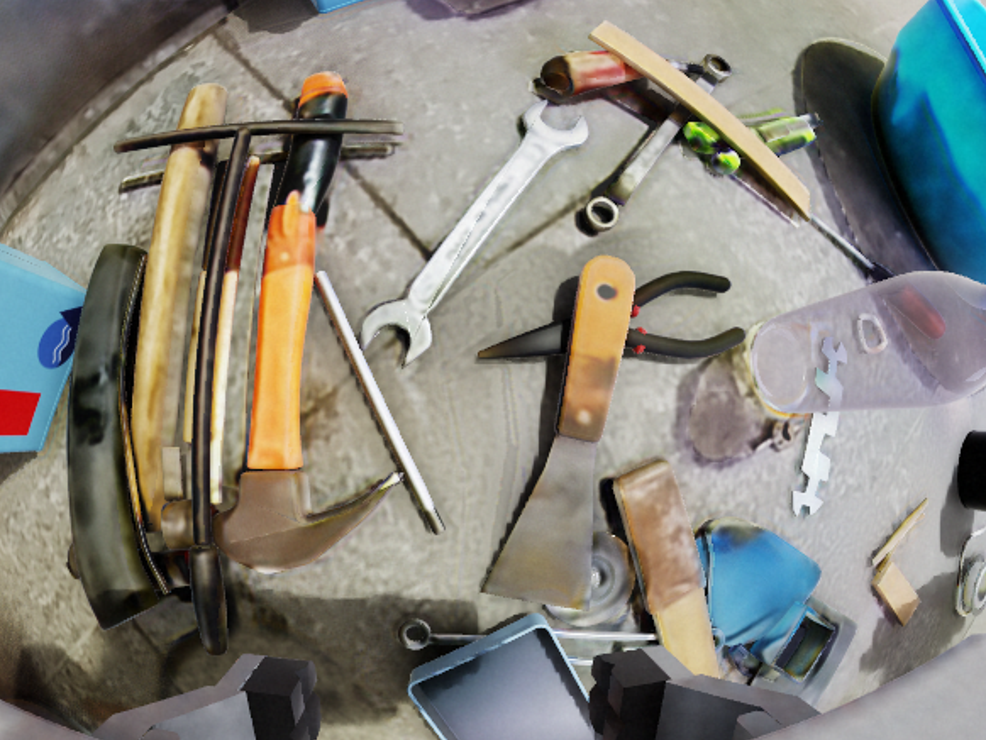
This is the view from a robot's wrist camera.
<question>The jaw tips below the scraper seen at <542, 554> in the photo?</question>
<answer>yep</answer>
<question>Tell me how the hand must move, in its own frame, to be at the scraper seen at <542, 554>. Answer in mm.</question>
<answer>right: 53 millimetres, down: 12 millimetres, forward: 153 millimetres</answer>
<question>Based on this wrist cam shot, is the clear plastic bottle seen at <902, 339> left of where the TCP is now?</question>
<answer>nope</answer>
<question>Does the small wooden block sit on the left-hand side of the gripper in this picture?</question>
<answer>nope</answer>
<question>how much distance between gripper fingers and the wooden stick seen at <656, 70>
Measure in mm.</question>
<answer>around 342 millimetres</answer>
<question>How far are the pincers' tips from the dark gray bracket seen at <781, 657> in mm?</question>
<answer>around 302 millimetres</answer>
